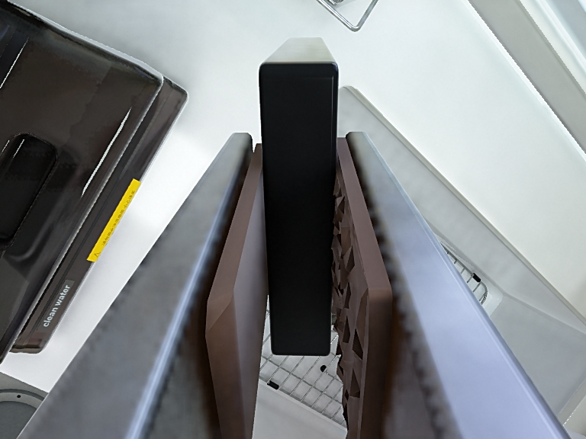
> Which is the far one, the wire bottle caddy at (322, 1) or the stainless sink grid at (323, 367)?
the stainless sink grid
> Which is the far one, the spot at (417, 176) or the spot at (304, 229)?
the spot at (417, 176)
> Which is the far one, the spot at (33, 391) or the spot at (18, 15)?
the spot at (33, 391)
> Which is the far one, the spot at (43, 403) or the spot at (313, 408)?
the spot at (313, 408)
> The spot at (281, 75) — depth, in centimetres? Round it. Don't use digits.
six centimetres
> distance from the stainless sink grid at (323, 367) to the wire bottle caddy at (322, 1), in centimetres? Round it. Don't use digits.
sixty-five centimetres
